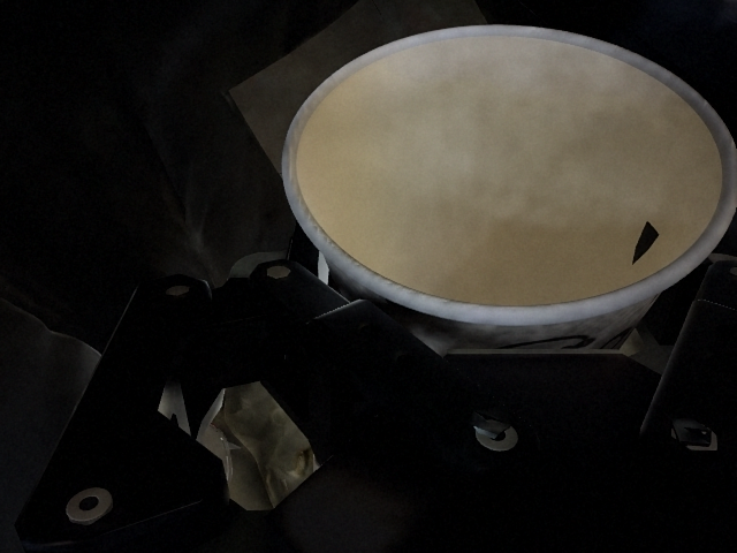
**what depth is the point at x=143, y=32 at
Give it in centimeters. Roughly is fine. Just the number.**
38

**Pick the nearer of the point at x=7, y=202 and the point at x=456, y=396.**
point at x=456, y=396

**Ranking the point at x=63, y=301 and the point at x=184, y=123 by distance from the camera, which comes out farther?**
point at x=63, y=301

**Tell me the distance from the viewpoint to the point at x=235, y=506. Give it in centimeters. Roughly is fine. Just the number.**
8

**i need the depth for the point at x=71, y=92
Give it in centimeters. Roughly is fine. Just the number.**
38

**How far does the point at x=456, y=396 sit from the point at x=235, y=506, in centimeters? Roughly is fine. Just the number.**
3

**distance the point at x=63, y=301 and the point at x=71, y=92
Give it in centimeters. Roughly is fine. Just the number.**
18

